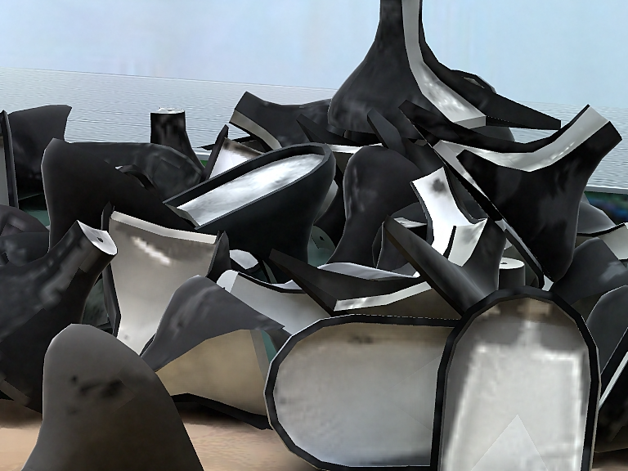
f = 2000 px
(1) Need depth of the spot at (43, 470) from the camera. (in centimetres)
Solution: Around 52.2 centimetres
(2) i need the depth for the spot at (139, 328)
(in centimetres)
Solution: Around 64.2 centimetres
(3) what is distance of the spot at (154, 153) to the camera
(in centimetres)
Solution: Around 83.6 centimetres
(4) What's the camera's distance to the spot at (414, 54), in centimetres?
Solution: Around 79.3 centimetres
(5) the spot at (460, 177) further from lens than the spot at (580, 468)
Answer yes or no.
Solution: Yes
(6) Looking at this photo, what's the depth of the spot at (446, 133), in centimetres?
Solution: Around 66.9 centimetres
